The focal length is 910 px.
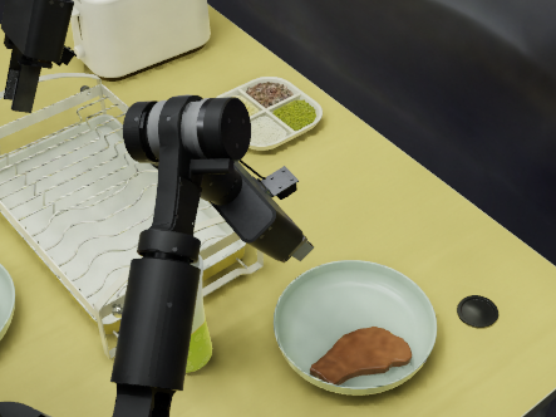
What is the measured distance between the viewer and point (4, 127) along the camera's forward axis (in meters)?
1.335

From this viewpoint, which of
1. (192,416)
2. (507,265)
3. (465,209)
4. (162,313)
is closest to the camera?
(162,313)

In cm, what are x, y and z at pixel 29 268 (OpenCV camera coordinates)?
(-33.4, 8.0, 124.3)

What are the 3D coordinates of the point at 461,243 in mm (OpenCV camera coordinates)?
(258, 49, 1268)

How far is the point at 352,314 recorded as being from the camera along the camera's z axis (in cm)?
117.2

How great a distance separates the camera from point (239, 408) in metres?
1.078

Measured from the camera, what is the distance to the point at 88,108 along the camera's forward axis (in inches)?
58.87

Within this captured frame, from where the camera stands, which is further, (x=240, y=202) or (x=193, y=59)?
(x=193, y=59)

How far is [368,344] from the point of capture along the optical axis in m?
1.119

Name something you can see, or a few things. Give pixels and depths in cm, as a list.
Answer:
- brown meat (367, 349): 111.4 cm
- light green plate (390, 297): 119.1 cm
- white toaster (111, 16): 145.7 cm

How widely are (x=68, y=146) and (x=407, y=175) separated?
523 millimetres

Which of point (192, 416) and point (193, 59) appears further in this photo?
point (193, 59)

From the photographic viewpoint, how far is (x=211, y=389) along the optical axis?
3.600ft

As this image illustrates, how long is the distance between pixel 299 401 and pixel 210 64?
708 mm

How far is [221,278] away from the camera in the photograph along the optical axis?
120.7cm

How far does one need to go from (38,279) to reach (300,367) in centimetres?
37.9

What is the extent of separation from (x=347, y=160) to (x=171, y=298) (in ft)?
2.275

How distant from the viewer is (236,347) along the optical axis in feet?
3.748
